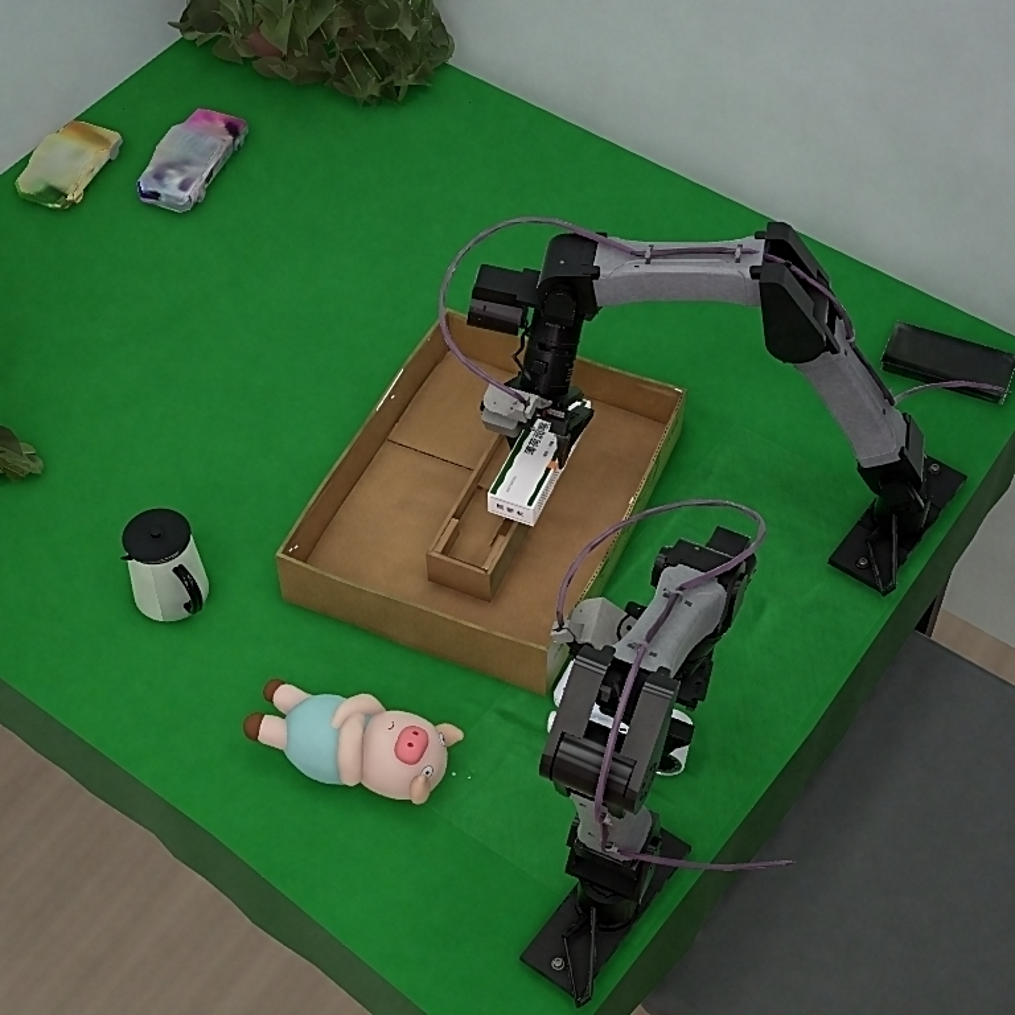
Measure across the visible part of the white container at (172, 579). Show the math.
Real size ~ 8.4 cm
Edge pixels: (133, 592), (203, 569)
Apparent size = sqrt((203 - 133)**2 + (592 - 569)**2) = 74 px
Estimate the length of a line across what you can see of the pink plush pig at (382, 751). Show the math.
Real size ~ 18.3 cm
Edge pixels: (285, 716), (443, 774)
Apparent size = sqrt((443 - 285)**2 + (774 - 716)**2) = 168 px
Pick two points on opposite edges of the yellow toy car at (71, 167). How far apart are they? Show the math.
Real size ~ 9.0 cm
Edge pixels: (42, 142), (89, 182)
Apparent size = sqrt((89 - 42)**2 + (182 - 142)**2) = 62 px
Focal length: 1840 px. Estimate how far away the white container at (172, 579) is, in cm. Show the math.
Depth = focal length * real size / apparent size = 1840 * 8.4 / 74 = 208.9 cm
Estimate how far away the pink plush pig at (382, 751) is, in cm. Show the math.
Depth = focal length * real size / apparent size = 1840 * 18.3 / 168 = 200.4 cm
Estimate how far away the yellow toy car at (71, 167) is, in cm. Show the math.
Depth = focal length * real size / apparent size = 1840 * 9.0 / 62 = 267.1 cm
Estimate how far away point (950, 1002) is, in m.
2.115
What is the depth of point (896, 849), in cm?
223.3
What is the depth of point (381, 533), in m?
2.221
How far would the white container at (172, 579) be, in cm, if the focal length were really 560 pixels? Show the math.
Depth = focal length * real size / apparent size = 560 * 8.4 / 74 = 63.6 cm
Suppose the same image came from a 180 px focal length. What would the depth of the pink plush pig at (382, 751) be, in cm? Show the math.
Depth = focal length * real size / apparent size = 180 * 18.3 / 168 = 19.6 cm
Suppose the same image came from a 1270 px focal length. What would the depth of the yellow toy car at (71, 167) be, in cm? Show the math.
Depth = focal length * real size / apparent size = 1270 * 9.0 / 62 = 184.4 cm
